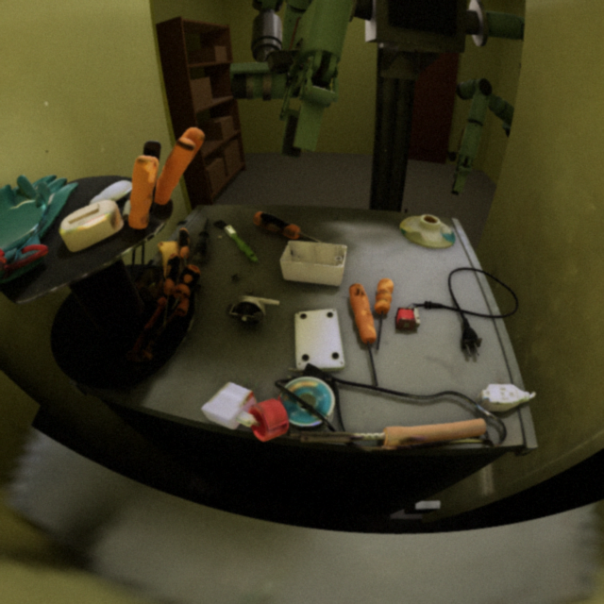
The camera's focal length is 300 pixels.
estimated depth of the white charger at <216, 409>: 274 mm
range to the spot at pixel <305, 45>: 246 mm
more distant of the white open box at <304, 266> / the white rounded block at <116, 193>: the white open box
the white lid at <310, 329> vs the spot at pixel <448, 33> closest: the white lid at <310, 329>
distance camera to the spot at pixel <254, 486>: 643 mm
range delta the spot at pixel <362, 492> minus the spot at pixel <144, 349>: 147 mm
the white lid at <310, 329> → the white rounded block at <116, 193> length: 287 mm
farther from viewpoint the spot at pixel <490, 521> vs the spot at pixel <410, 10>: the spot at pixel <490, 521>
